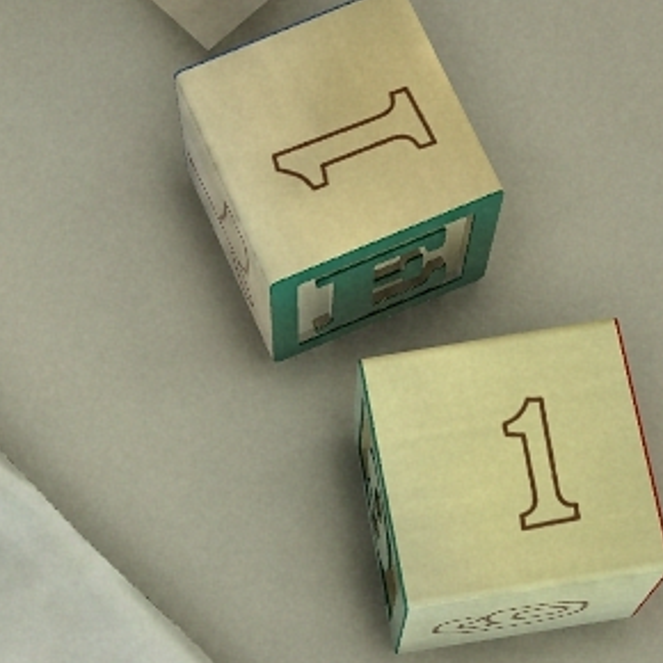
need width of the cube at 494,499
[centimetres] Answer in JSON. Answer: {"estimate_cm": 3.4}
